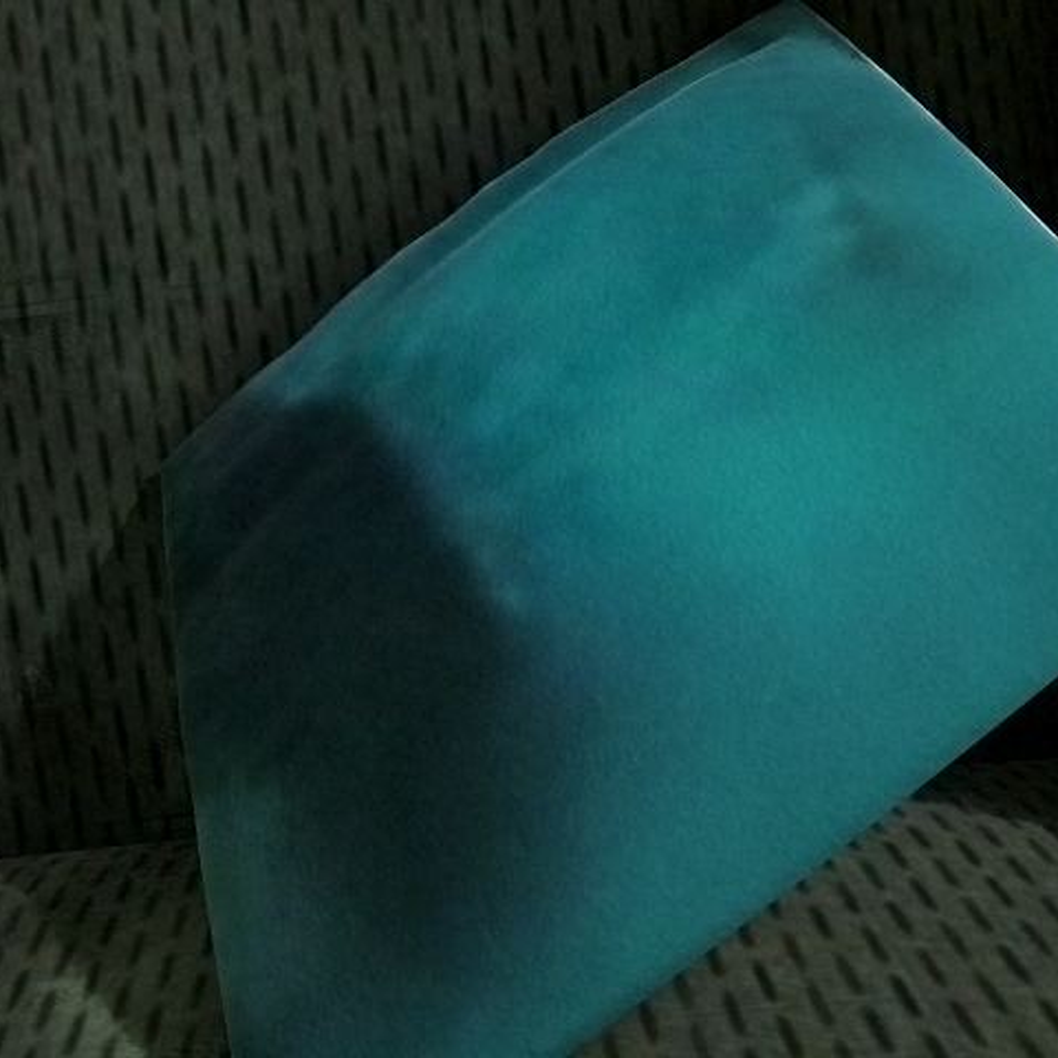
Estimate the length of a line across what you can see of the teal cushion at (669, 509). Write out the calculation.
True span ≈ 24.0 cm
Edge pixels: (202, 884), (1037, 216)
Span in the image = √((1037 - 202)² + (884 - 216)²) = 1069 px
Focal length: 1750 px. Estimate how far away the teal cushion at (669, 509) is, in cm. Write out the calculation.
Depth = focal length · true span / span in the image = 1750 · 24.0 / 1069 = 39.3 cm
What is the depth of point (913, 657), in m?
0.33
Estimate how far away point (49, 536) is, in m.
0.54
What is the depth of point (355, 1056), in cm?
33.2
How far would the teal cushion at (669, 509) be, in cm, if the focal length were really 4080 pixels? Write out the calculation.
Depth = focal length · true span / span in the image = 4080 · 24.0 / 1069 = 91.6 cm
